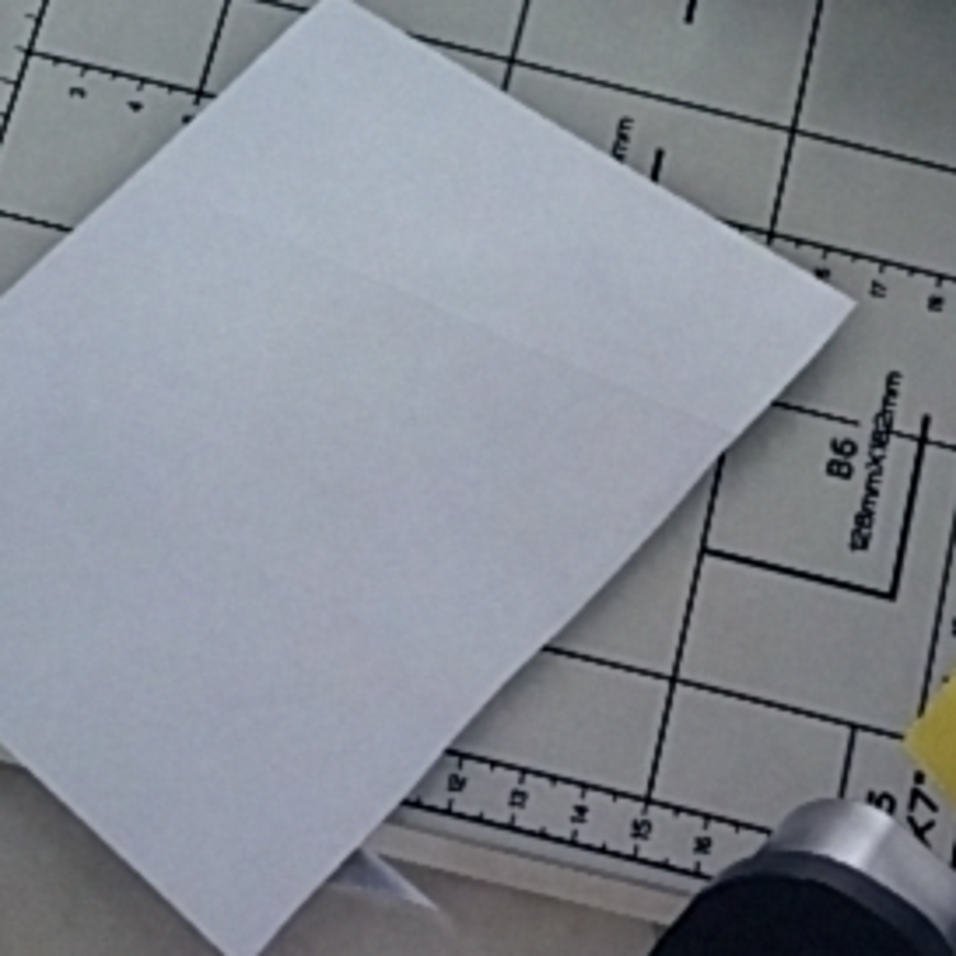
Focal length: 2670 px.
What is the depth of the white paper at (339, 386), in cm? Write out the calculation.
Real span ≈ 13.8 cm
Opposite edges: (3, 744), (576, 136)
Apparent span = √((576 − 3)² + (744 − 136)²) = 835 px
Distance = focal length × real span ÷ apparent span = 2670 × 13.8 ÷ 835 = 44.1 cm
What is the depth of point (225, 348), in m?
0.437
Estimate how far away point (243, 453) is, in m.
0.431
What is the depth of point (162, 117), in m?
0.452
